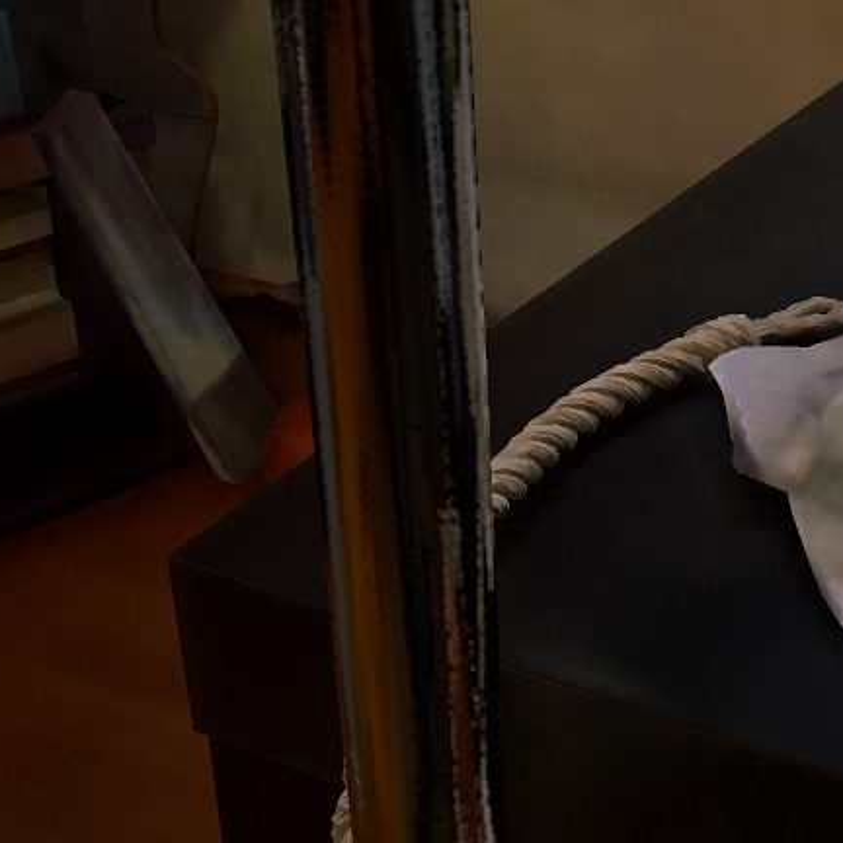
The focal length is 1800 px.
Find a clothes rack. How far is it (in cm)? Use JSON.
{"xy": [352, 139], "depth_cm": 21.1}
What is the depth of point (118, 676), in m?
1.127
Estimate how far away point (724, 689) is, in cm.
36.0
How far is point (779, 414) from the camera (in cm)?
43.0
